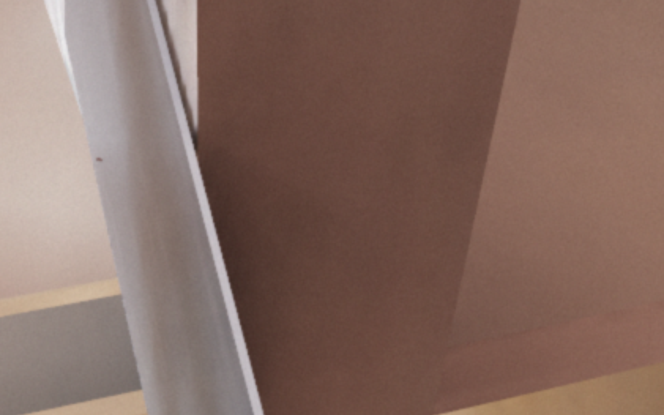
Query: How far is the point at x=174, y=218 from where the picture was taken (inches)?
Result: 5.1 inches
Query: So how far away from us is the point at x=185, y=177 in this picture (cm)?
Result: 11.9 centimeters
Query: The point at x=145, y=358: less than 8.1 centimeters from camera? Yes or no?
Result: no
